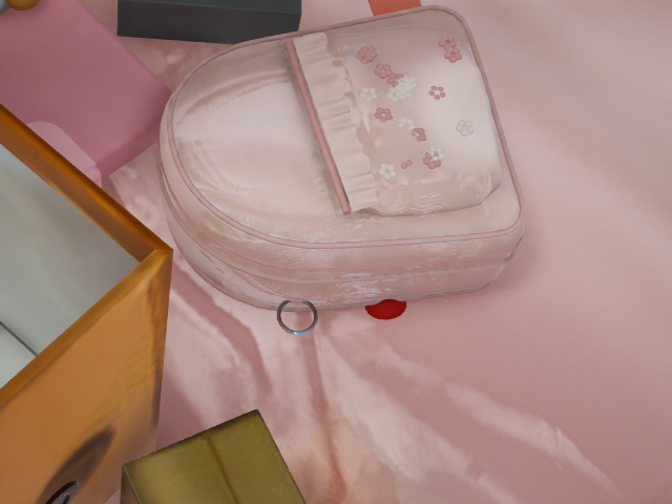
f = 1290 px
[request] So which is further, the surface at (599, 192) or the surface at (356, 168)?
[reply] The surface at (599, 192).
[request] depth from camera for the pink zip pouch at (390, 125)
[reply] 39.9 centimetres.
[request] What's the camera depth reading for the surface at (37, 112)?
[reply] 42.4 centimetres.
[request] Is the separation between the surface at (562, 305) and the camera under 20 centimetres? Return a boolean.
[reply] False
[request] Could you estimate how far the surface at (563, 180) is from the camera?
[reply] 46.7 centimetres.
[request] what is distance of the surface at (203, 357) to the camera
[reply] 40.9 centimetres.
[request] What's the range from the camera to the surface at (438, 154)?
[reply] 39.8 centimetres.
